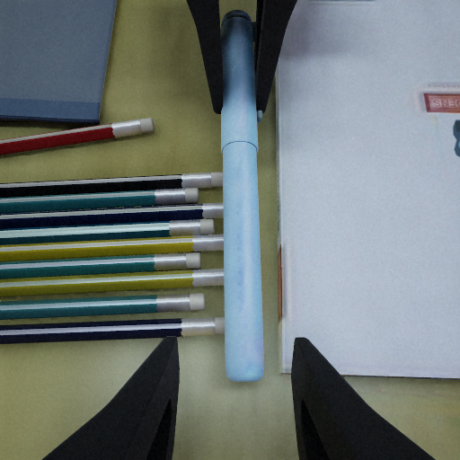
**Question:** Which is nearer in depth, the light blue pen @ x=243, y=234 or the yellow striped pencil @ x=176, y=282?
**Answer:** light blue pen

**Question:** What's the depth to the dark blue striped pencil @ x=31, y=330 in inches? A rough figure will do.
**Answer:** 6

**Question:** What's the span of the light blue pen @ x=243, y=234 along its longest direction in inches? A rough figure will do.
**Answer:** 3

